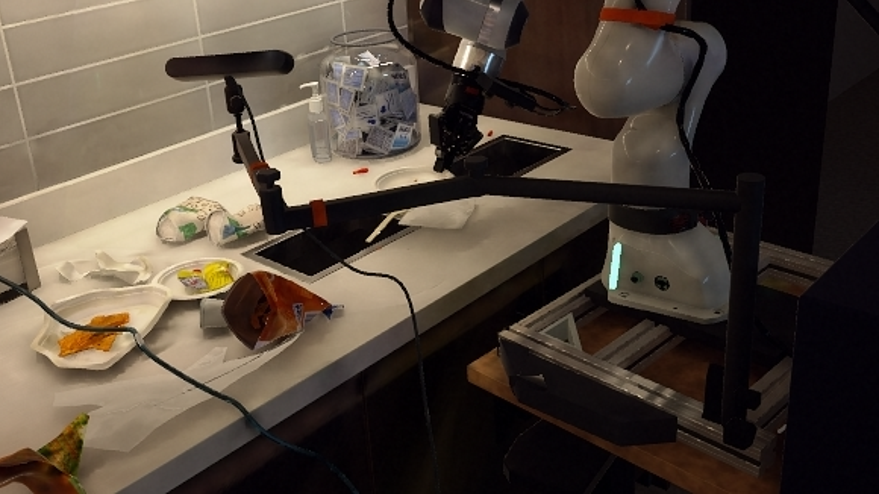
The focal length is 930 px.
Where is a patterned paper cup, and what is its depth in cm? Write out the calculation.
Pixel: (172, 220)
Opposite edges: (157, 235), (219, 201)
Span in pixels = sqrt((219 - 157)^2 + (235 - 201)^2) = 71 px
True span: about 12.9 cm
Distance = focal length * true span / span in pixels = 930 * 12.9 / 71 = 169.0 cm
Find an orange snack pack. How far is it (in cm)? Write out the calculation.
Pixel: (246, 290)
Opposite edges: (231, 331), (297, 284)
Span in pixels = sqrt((297 - 231)^2 + (331 - 284)^2) = 81 px
True span: about 11.8 cm
Distance = focal length * true span / span in pixels = 930 * 11.8 / 81 = 135.5 cm
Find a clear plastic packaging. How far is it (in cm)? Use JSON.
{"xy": [140, 400], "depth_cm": 119.5}
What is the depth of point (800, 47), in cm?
233.2
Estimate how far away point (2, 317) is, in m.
1.49
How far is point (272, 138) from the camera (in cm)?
209.4
